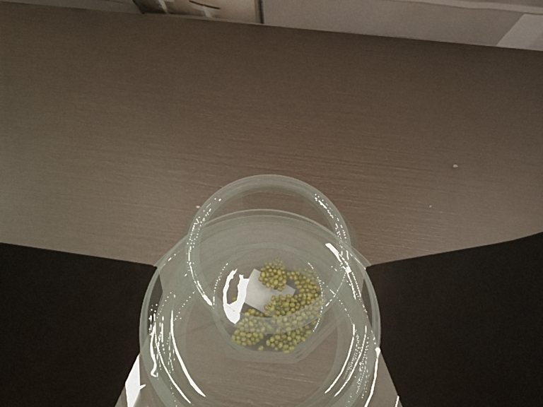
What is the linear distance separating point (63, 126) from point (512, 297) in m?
0.47

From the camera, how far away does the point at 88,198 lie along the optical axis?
0.37m

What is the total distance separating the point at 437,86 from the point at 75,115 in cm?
45.2

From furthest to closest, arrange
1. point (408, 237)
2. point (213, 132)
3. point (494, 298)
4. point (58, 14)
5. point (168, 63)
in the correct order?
1. point (58, 14)
2. point (168, 63)
3. point (213, 132)
4. point (408, 237)
5. point (494, 298)

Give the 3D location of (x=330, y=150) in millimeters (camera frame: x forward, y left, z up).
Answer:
(396, -68, 60)

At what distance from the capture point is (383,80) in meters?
0.45

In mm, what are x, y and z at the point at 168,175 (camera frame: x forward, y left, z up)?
(380, 113, 31)

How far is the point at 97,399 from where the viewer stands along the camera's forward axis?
7.0 cm

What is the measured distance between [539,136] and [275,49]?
34.2cm

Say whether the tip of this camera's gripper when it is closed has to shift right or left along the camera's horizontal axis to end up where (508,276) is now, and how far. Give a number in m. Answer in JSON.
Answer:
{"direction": "right", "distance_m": 0.034}

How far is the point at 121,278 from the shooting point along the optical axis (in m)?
0.08

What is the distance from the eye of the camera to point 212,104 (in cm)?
42.7

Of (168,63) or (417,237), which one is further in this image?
(168,63)

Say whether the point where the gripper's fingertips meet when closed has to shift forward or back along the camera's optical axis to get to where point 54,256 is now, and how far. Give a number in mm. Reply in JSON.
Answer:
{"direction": "back", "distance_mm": 50}

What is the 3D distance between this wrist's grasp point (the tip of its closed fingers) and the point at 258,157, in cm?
29.6

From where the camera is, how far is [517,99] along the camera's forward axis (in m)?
0.43

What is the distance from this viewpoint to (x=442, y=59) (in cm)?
46.5

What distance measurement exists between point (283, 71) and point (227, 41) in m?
0.10

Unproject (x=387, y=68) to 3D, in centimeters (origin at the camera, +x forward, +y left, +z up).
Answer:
(45.6, -15.3, 17.8)

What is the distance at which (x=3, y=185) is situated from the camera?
0.37 meters

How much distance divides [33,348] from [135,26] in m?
0.54

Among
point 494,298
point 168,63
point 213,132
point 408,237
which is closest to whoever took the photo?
point 494,298

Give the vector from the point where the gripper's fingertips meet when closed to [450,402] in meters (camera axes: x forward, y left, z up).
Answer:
(-0.047, -0.034, -0.010)

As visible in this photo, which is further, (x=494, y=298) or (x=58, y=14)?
(x=58, y=14)

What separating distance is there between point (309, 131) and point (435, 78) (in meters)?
0.19

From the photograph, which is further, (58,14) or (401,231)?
(58,14)

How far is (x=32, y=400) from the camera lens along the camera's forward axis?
5.2 centimetres
